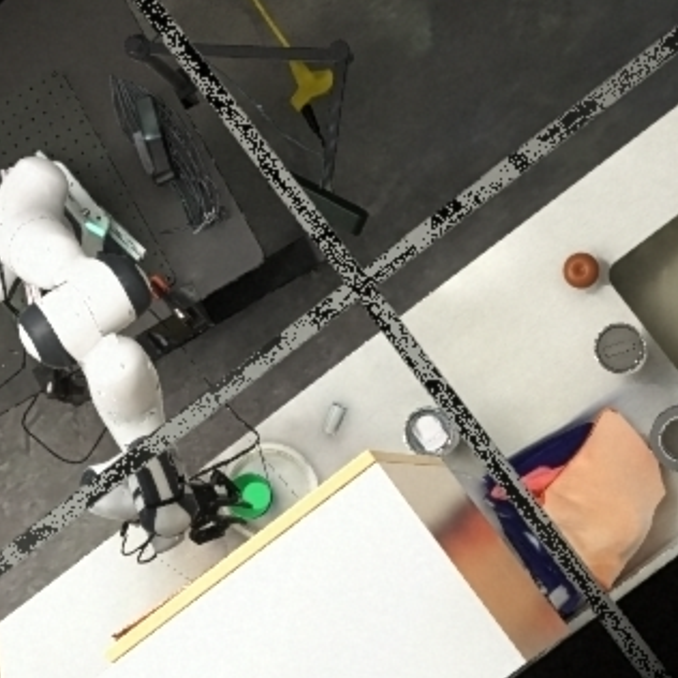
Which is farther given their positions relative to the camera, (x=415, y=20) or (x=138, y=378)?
(x=415, y=20)

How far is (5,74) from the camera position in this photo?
496.5 centimetres

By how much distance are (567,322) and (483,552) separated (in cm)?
93.6

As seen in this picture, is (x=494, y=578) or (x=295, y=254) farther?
(x=295, y=254)

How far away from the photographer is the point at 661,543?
477.4 centimetres

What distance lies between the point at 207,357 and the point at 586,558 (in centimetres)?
134.1

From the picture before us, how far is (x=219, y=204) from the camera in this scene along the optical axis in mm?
4863

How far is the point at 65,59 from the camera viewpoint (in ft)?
16.235

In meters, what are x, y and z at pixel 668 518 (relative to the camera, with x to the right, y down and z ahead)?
(0.577, 0.314, 4.775)

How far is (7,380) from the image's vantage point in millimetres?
4879

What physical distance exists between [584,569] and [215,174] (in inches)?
82.18

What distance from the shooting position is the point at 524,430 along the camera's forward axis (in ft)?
15.825

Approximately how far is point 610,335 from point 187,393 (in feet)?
4.555

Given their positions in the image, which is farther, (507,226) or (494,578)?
(507,226)

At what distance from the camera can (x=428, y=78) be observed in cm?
576.6

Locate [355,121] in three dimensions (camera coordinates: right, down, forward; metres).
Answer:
(0.034, -0.462, 5.786)

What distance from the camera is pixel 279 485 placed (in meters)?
4.886
